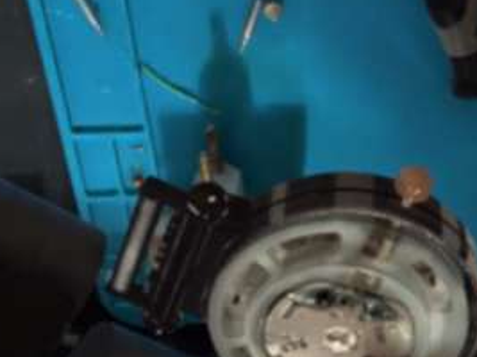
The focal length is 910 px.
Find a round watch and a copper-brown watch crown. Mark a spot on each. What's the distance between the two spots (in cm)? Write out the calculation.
Round watch: pixel (313, 338), depth ≈ 10.8 cm
Copper-brown watch crown: pixel (413, 177), depth ≈ 9.9 cm
Difference across the image ≈ 2.2 cm
Depth difference = 10.8 − 9.9 = 0.9 cm
Total distance = √(difference across the image² + depth difference²) = √(2.2² + 0.9²) = 2.4 cm
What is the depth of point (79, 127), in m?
0.336
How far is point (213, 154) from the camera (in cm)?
32.8
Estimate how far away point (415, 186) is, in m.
0.099
